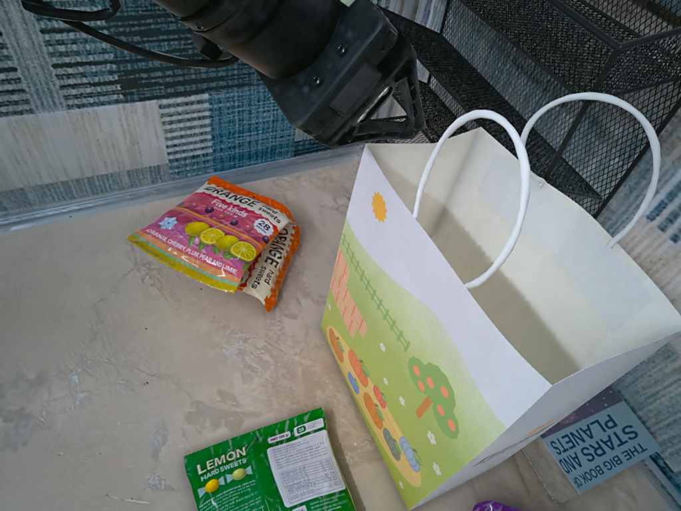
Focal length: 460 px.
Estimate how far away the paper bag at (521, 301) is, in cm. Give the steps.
True size ≈ 21.8 cm
Edges: (442, 135), (574, 410)
Apparent size = √((574 − 442)² + (410 − 135)²) = 305 px
Distance from the camera = focal length × true size / apparent size = 460 × 21.8 / 305 = 32.9 cm
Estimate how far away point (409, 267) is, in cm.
32.2
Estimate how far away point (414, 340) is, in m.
0.34
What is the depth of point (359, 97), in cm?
22.8
